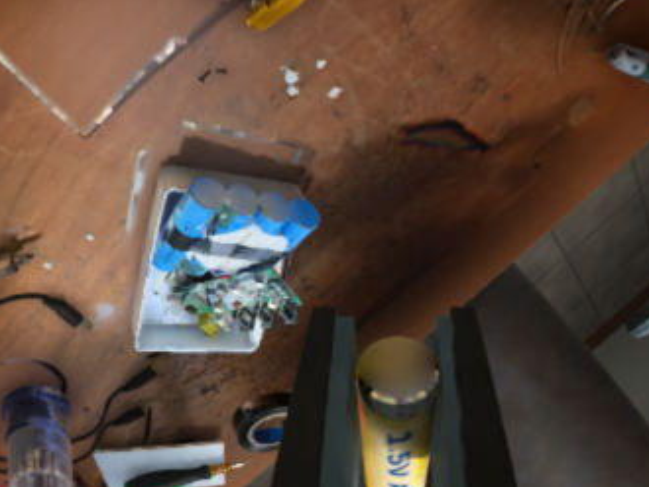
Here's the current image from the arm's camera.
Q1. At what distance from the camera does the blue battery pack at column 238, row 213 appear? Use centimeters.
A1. 24.5 centimeters

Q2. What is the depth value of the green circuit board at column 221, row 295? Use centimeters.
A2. 31.1 centimeters

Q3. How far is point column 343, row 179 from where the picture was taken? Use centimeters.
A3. 31.3 centimeters

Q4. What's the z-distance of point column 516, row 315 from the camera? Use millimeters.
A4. 454 millimeters

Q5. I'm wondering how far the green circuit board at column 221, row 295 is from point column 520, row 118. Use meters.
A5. 0.229 meters

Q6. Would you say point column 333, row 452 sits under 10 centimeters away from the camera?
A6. Yep

